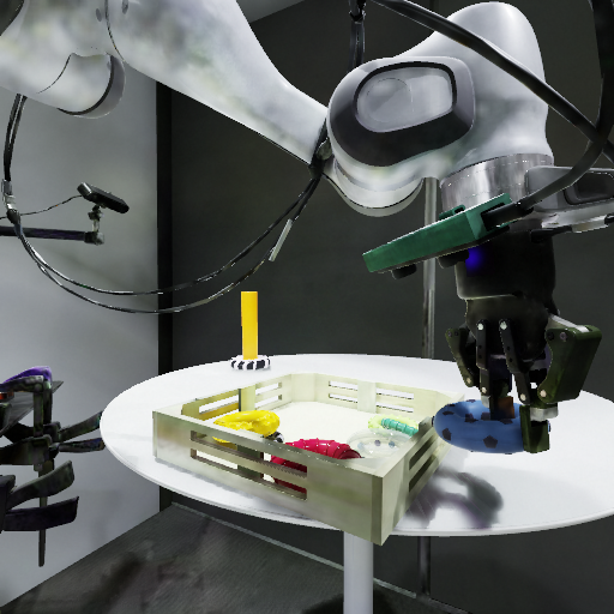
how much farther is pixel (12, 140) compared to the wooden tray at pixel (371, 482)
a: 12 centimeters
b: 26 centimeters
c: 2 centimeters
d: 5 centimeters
b
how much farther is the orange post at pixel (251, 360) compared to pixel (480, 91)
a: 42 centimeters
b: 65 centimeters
b
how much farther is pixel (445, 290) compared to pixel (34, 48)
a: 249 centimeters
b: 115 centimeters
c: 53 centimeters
b
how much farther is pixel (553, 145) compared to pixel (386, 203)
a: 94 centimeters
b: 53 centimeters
a
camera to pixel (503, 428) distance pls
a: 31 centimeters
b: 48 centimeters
a
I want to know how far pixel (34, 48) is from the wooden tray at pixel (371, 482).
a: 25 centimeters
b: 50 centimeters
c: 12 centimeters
b
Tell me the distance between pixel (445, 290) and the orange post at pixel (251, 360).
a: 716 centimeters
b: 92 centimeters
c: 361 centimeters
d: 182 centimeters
b
